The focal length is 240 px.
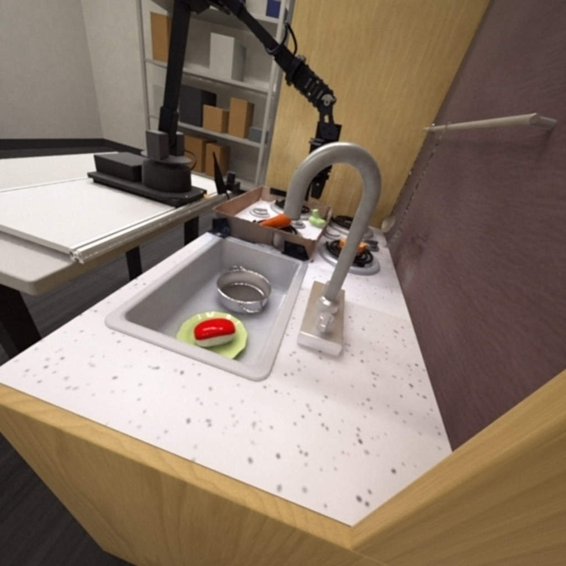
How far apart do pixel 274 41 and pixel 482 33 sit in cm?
40.7

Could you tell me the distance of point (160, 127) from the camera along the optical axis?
50.9 centimetres

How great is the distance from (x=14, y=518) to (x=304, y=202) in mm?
959

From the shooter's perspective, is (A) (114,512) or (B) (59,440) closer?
(B) (59,440)

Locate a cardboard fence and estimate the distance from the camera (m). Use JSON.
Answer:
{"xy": [270, 236], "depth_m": 0.467}

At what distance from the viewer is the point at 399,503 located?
12.3 centimetres

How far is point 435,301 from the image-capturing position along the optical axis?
13.01 inches

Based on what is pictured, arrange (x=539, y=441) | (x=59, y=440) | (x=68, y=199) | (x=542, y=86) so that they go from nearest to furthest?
1. (x=539, y=441)
2. (x=59, y=440)
3. (x=542, y=86)
4. (x=68, y=199)

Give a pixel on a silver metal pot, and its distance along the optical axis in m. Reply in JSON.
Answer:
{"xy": [241, 297], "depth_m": 0.438}

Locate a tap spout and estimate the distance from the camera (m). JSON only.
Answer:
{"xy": [339, 273], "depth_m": 0.296}

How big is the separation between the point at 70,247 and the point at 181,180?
0.29 metres

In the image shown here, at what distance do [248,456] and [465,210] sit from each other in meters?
0.39

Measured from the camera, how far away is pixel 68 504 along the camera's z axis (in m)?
0.32

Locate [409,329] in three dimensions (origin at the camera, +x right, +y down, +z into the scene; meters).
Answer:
(0.187, 0.069, 0.361)

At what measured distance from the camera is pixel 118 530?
0.33 meters

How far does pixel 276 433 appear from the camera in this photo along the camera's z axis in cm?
20.3

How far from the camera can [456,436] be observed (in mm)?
223

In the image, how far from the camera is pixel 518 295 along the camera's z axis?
0.21 metres

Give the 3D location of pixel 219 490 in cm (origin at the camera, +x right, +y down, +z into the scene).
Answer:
(-4.3, 14.0, 16.5)

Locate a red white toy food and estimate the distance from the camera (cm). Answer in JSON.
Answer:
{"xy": [221, 327], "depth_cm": 32.7}

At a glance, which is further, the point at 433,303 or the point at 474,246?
the point at 433,303
